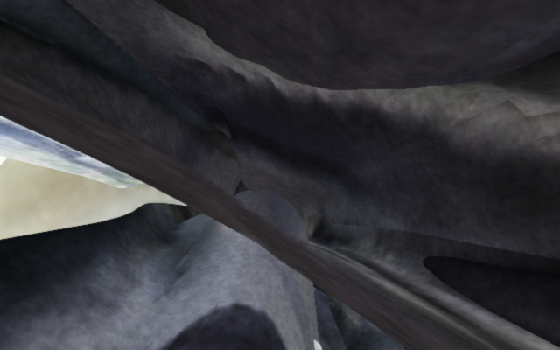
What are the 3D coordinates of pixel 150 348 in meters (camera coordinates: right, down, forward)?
(-0.036, 0.048, 0.070)

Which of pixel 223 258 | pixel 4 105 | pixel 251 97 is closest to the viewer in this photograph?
pixel 4 105

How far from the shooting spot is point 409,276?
10.4 cm

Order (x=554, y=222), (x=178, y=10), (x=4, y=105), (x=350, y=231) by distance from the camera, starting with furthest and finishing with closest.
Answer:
1. (x=350, y=231)
2. (x=178, y=10)
3. (x=554, y=222)
4. (x=4, y=105)

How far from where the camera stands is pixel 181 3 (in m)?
0.074

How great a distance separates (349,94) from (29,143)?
0.317m

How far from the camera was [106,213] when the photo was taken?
2.034 ft

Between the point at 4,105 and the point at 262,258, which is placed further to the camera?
the point at 262,258

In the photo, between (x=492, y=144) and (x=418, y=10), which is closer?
(x=418, y=10)

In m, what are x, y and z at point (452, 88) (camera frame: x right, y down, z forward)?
(0.047, -0.023, 0.068)

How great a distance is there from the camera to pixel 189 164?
0.646 ft

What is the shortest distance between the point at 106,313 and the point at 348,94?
108mm

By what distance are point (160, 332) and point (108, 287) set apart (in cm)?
2.2

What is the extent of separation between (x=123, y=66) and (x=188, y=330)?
0.322ft

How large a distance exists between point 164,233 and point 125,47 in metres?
0.112

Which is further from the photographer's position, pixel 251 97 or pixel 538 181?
pixel 251 97

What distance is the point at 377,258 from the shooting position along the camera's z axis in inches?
5.23

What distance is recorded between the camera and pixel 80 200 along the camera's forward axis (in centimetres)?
62.6

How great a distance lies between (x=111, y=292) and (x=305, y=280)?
8.3 centimetres

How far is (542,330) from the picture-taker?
0.193 ft

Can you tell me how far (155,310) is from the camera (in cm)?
8.5

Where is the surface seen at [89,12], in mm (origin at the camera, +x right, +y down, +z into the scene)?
(-92, -79, 123)

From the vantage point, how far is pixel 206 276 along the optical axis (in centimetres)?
10.2
